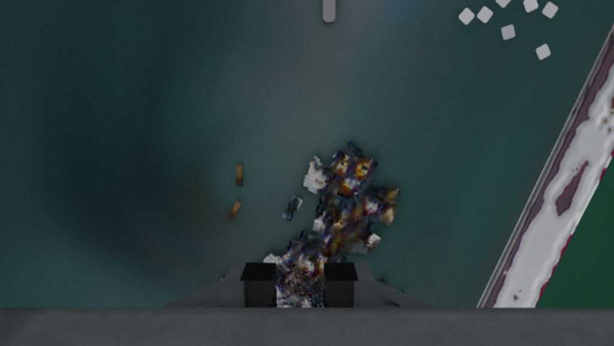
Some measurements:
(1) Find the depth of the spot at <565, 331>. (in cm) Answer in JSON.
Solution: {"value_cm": 7.6}
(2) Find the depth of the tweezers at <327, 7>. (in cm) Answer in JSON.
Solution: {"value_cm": 30.1}
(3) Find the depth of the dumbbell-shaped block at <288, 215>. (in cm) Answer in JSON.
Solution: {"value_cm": 33.6}
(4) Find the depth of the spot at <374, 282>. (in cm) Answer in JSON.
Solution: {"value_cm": 11.8}
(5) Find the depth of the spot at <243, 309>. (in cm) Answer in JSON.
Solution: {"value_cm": 8.7}
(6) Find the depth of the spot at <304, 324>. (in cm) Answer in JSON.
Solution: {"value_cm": 7.9}
